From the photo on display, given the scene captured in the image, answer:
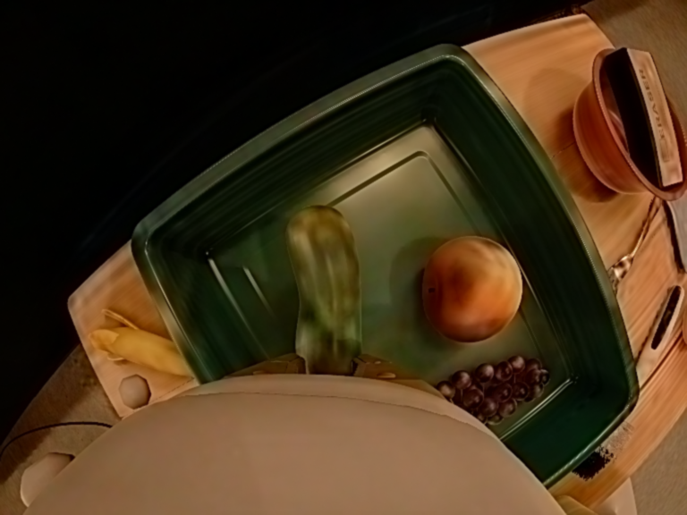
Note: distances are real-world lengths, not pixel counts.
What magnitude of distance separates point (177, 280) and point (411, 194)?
190 millimetres

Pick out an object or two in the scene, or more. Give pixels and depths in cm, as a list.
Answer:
- rectangular block (639,87): 15.3 cm
- orange fruit (482,284): 16.9 cm
- yellow banana (168,353): 22.5 cm
- dark purple grapes (474,396): 21.1 cm
- green cucumber (337,296): 14.7 cm
- silver fork (621,267): 23.7 cm

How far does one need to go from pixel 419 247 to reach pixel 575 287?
13.2 centimetres

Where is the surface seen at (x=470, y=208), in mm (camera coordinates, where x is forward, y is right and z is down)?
(245, 106, -41)

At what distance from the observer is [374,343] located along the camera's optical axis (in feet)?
0.792

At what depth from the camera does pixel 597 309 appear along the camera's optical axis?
17.7 centimetres

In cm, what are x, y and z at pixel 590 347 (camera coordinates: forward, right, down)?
(20.0, 21.0, 7.6)

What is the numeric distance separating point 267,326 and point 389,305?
0.329 feet

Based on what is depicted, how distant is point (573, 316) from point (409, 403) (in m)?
0.240

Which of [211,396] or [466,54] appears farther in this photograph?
[466,54]

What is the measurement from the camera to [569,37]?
25.6cm

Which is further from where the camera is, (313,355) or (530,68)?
(530,68)

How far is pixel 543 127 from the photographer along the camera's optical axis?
0.823 ft

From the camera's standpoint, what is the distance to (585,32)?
25.6 centimetres

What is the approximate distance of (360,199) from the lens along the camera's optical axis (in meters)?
0.247

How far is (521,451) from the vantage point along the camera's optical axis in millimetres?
205

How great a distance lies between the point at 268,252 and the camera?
0.811 ft

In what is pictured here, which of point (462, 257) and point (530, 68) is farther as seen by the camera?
point (530, 68)
